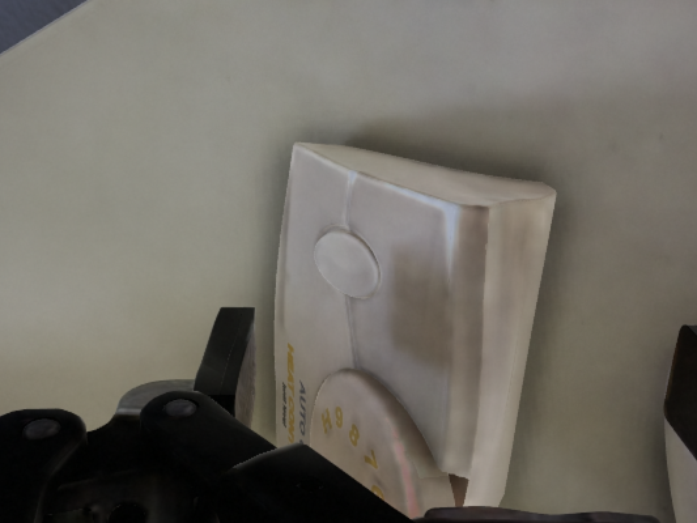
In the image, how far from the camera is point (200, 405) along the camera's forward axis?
0.383 feet

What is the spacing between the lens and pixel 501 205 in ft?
0.54

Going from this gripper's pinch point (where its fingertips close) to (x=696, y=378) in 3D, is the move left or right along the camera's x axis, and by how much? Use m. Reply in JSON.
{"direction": "right", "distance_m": 0.043}

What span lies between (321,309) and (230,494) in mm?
107

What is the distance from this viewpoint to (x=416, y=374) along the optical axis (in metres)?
0.17

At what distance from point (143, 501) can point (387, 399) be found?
0.252ft

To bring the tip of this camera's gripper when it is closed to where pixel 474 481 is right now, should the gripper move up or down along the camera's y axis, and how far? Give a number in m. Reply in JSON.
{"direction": "down", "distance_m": 0.033}

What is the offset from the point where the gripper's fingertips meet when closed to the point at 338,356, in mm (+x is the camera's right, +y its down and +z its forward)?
(-26, 8, 22)

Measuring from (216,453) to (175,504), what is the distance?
1.6 cm

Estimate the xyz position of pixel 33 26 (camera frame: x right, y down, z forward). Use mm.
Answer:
(-349, -260, 877)

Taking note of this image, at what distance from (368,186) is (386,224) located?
0.01 meters

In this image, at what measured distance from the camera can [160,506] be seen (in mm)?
114

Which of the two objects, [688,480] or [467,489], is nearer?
[467,489]

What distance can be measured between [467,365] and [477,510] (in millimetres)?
63

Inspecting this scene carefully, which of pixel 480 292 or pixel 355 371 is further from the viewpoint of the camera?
pixel 355 371

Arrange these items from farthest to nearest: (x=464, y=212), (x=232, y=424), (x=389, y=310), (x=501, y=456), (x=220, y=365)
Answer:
(x=501, y=456) → (x=389, y=310) → (x=464, y=212) → (x=220, y=365) → (x=232, y=424)

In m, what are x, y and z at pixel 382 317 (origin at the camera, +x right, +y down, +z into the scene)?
(0.008, 0.013, 0.180)

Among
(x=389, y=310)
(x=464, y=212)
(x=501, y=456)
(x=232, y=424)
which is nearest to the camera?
(x=232, y=424)

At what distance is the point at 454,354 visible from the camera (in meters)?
0.16

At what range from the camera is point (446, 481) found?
6.79 inches

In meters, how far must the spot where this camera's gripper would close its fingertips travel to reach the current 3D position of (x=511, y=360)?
0.03

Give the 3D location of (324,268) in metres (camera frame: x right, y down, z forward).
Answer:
(-0.006, 0.002, 0.195)

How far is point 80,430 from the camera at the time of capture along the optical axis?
0.11 m

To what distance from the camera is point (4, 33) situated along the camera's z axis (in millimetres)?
880

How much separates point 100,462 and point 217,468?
0.02 metres

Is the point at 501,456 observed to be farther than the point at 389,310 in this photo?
Yes

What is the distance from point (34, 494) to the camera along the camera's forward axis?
0.317 ft
